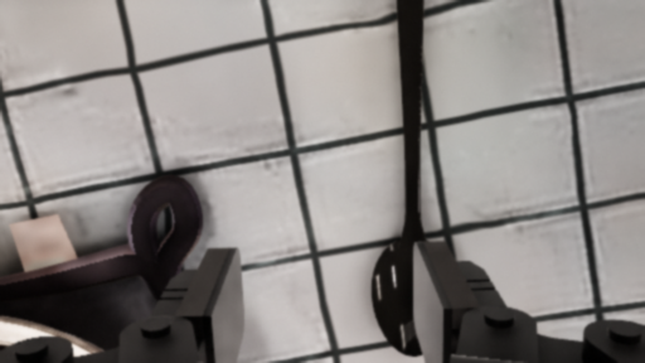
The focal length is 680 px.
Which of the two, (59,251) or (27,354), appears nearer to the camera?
(27,354)

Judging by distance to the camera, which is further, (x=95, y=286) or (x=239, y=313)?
(x=95, y=286)

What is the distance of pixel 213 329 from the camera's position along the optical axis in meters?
0.123

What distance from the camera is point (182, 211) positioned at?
0.231 m

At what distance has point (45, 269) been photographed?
0.238 meters

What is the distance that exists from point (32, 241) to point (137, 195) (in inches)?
1.68

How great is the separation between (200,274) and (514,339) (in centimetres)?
6.4

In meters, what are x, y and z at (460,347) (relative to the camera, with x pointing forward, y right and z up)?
(0.106, 0.021, -0.026)

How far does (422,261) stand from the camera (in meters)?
0.144

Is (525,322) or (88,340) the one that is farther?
(88,340)

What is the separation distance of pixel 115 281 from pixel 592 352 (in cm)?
17.5

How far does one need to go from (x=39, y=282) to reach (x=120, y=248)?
3.0 cm

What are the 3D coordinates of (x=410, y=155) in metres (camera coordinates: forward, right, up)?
(0.231, 0.030, 0.009)

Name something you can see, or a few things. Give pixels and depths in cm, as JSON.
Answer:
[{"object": "black spoon", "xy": [397, 285], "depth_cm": 24.2}]

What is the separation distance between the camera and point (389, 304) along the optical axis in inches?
9.48

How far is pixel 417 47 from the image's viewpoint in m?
0.226

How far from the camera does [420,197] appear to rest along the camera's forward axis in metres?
0.233

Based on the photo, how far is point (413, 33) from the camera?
0.225 m
